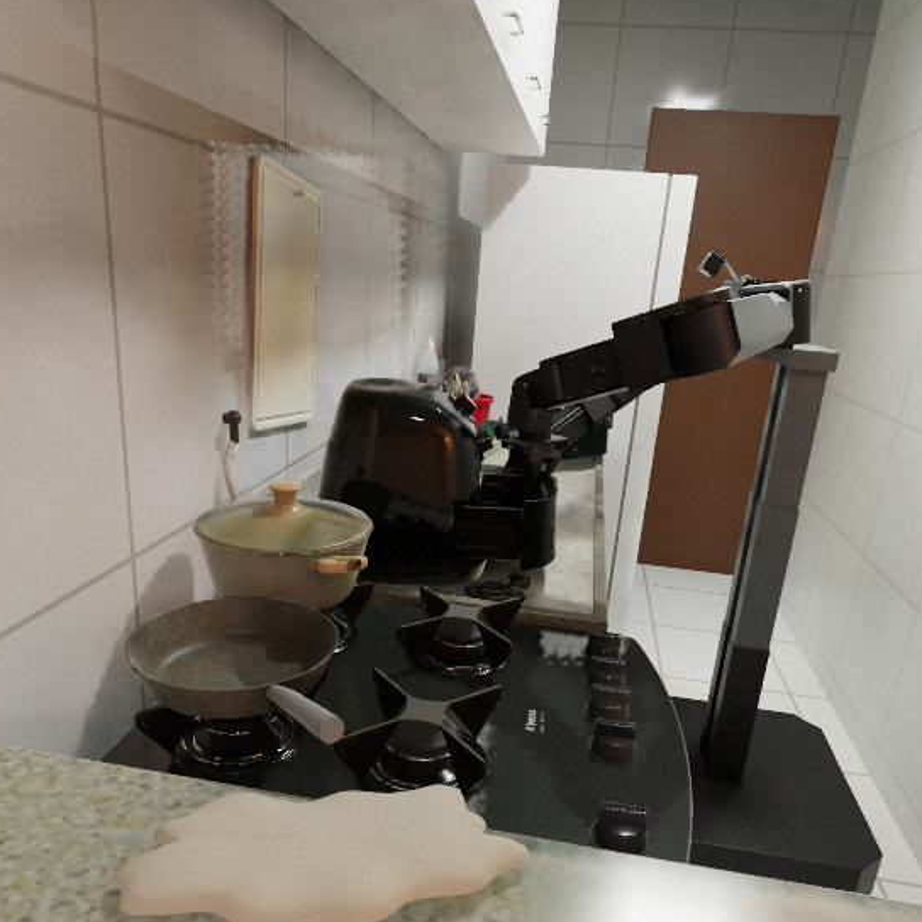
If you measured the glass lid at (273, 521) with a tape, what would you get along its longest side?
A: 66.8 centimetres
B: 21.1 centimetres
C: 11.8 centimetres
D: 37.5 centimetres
B: 21.1 centimetres

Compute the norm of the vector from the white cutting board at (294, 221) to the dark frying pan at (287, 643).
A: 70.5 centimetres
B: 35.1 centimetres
A: 70.5 centimetres

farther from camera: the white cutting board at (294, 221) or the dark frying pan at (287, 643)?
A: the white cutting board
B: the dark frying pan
A: the white cutting board

